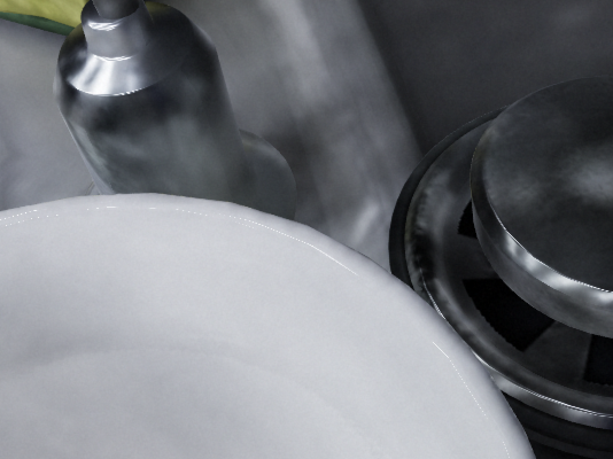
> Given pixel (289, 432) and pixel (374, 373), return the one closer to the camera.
Pixel (374, 373).
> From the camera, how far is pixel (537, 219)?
156 mm.
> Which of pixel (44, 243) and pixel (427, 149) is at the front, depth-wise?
Pixel (44, 243).
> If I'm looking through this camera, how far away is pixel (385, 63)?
228 mm.
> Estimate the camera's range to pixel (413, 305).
88 mm.
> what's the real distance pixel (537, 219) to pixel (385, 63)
83 mm.
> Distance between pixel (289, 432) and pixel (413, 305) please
37 mm.
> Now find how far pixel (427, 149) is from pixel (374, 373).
125 mm.
